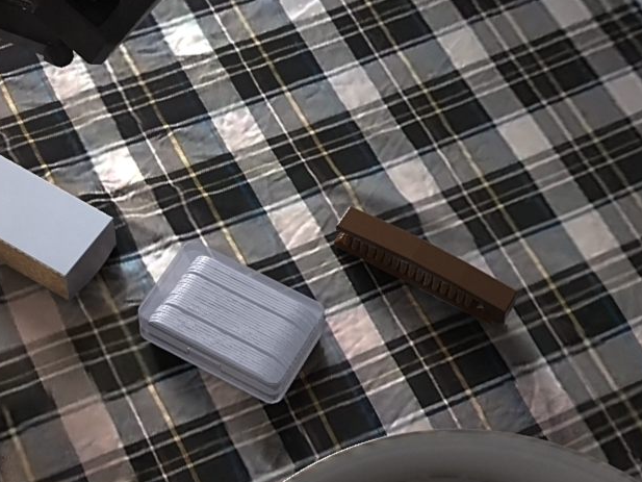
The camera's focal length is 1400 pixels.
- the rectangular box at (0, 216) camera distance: 68.4 centimeters
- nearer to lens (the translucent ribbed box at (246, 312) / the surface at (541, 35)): the translucent ribbed box at (246, 312)
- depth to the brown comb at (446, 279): 68.1 centimeters
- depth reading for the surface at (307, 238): 71.8 centimeters
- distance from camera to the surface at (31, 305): 68.7 centimeters
